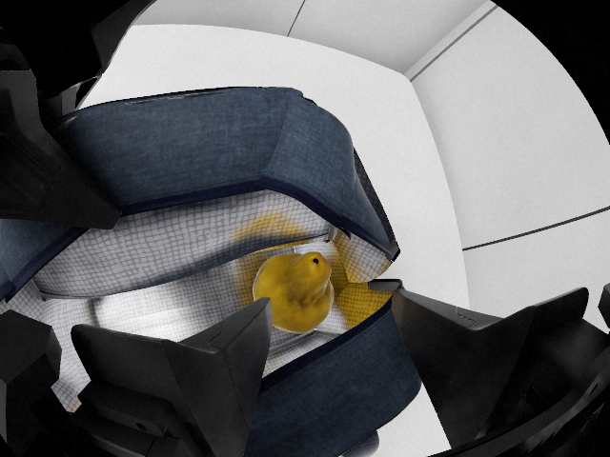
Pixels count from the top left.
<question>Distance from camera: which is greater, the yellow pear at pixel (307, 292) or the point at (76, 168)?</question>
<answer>yellow pear at pixel (307, 292)</answer>
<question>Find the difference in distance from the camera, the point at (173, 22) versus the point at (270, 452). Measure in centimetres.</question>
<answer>22.0</answer>
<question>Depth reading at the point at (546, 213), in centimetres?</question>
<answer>24.8</answer>
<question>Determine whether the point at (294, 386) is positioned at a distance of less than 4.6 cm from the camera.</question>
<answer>no</answer>
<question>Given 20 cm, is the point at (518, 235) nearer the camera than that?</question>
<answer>no</answer>
